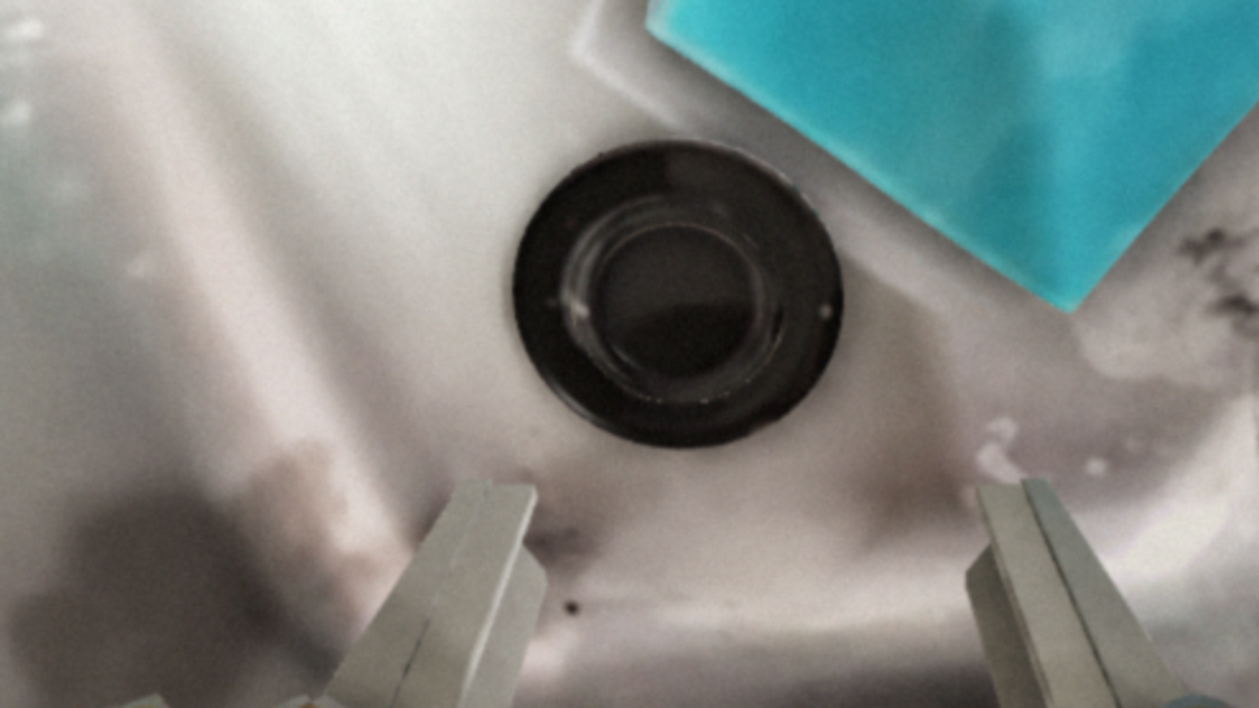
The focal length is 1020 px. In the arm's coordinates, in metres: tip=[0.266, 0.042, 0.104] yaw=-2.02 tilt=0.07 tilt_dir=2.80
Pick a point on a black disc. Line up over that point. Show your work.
Black disc: pixel (732, 319)
Going straight down, the gripper lands at: (754, 318)
Error right in the image ≈ -0.005 m
Error up in the image ≈ -0.001 m
Image right, in the arm's axes = (cos(yaw), sin(yaw)) = (cos(-2.02), sin(-2.02)) = (-0.434, -0.901)
Image up, in the arm's axes = (-sin(yaw), cos(yaw)) = (0.901, -0.434)
Move = error right * image right + error up * image up = -0.005 * (-0.434, -0.901) + (-0.001) * (0.901, -0.434) = (0.001, 0.005) m
Goal = tip + move = (0.266, 0.042) + (0.001, 0.005) = (0.267, 0.047) m
Distance to move = sqrt(0.001^2 + 0.005^2) = 0.005 m
Lined up before moving (within 0.02 m)? 0.005 < 0.02, so yes
